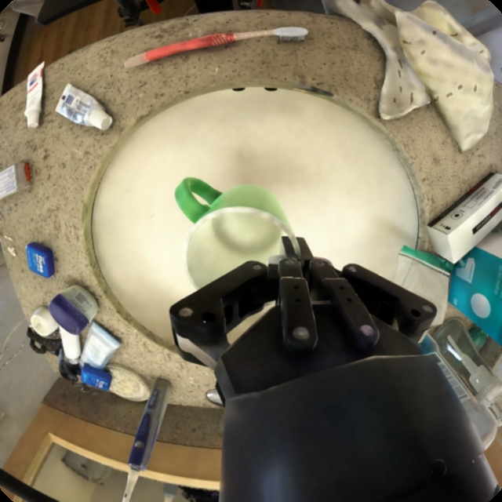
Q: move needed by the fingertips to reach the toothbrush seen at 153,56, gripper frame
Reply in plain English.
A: 12.7 centimeters to the left, 17.4 centimeters up and 8.1 centimeters forward in the gripper frame.
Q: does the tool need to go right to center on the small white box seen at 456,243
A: Yes.
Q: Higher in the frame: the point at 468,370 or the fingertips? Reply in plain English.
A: The fingertips are higher in the frame.
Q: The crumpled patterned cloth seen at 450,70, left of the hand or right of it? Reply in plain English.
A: Right, that's it.
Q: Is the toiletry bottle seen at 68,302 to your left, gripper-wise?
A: Yes.
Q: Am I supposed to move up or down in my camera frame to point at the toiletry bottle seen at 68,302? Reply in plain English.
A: Direction: down.
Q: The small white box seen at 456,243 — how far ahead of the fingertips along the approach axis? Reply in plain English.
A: Approx. 2.1 centimeters.
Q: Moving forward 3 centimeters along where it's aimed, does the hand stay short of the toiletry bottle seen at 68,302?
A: No.
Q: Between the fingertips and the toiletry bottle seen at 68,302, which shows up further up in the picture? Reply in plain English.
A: The fingertips are further up in the picture.
